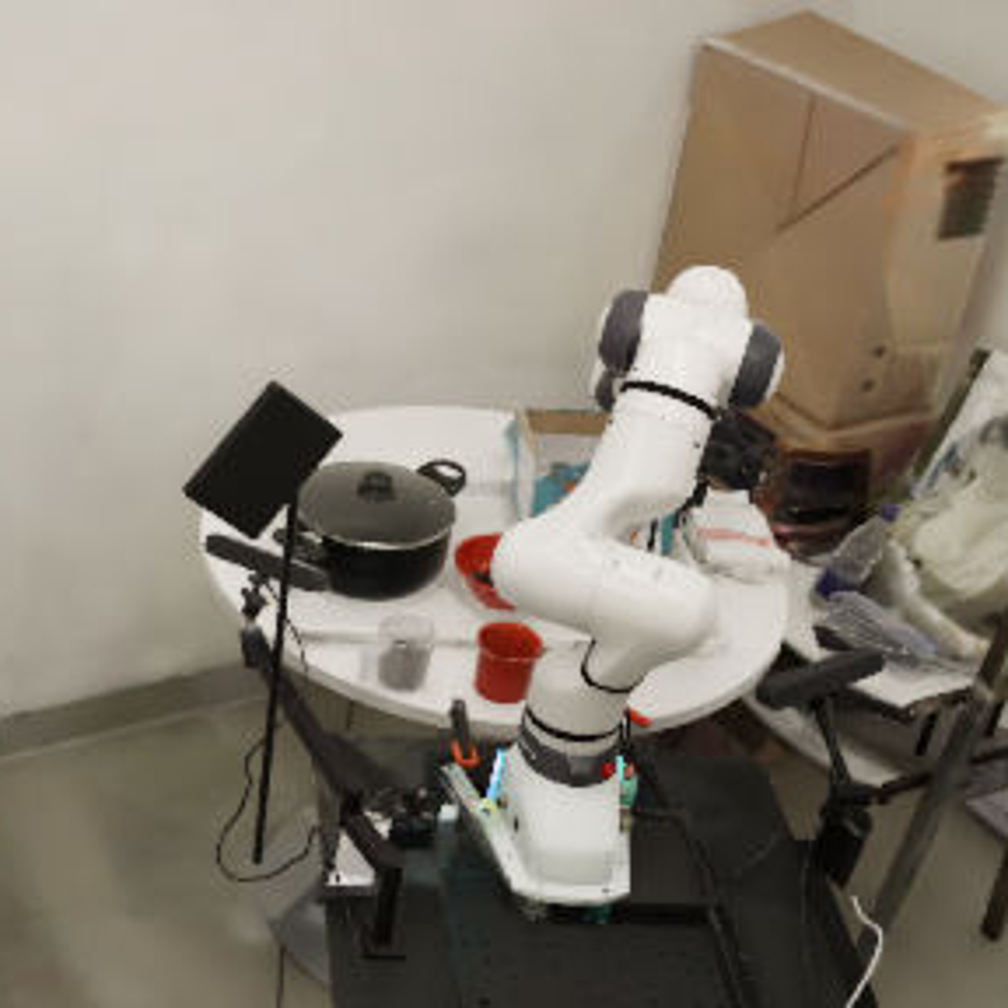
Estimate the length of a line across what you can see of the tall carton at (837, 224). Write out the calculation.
Actual span ≈ 57.1 cm
Opposite edges: (675, 176), (976, 265)
Apparent span = √((976 - 675)² + (265 - 176)²) = 314 px
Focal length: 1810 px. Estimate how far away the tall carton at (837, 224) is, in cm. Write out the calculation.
Depth = focal length × actual span / apparent span = 1810 × 57.1 / 314 = 329.1 cm
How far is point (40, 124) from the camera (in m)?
2.827
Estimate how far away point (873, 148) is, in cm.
302.7
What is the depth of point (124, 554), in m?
3.339
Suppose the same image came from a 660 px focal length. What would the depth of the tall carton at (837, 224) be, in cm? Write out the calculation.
Depth = focal length × actual span / apparent span = 660 × 57.1 / 314 = 120.0 cm
